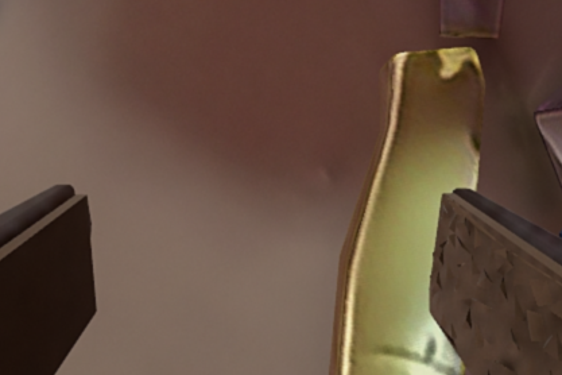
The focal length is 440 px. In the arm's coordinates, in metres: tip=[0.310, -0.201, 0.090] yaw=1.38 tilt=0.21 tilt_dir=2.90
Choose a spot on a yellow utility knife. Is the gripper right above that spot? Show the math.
Yellow utility knife: at (431, 154)
Where the gripper would land: (260, 210)
Error right in the picture ≈ 0.054 m
Error up in the picture ≈ 0.021 m
Picture right, in the arm's axes = (cos(yaw), sin(yaw)) = (cos(1.38), sin(1.38)) = (0.190, 0.982)
Picture up, in the arm's axes = (-sin(yaw), cos(yaw)) = (-0.982, 0.190)
Move = error right × picture right + error up × picture up = 0.054 × (0.190, 0.982) + 0.021 × (-0.982, 0.190) = (-0.010, 0.057) m
Goal = tip + move = (0.310, -0.201) + (-0.010, 0.057) = (0.300, -0.144) m
Distance to move = √((-0.010)² + 0.057²) = 0.058 m
Lined up (within 0.02 m)? 0.058 ≥ 0.02, so no
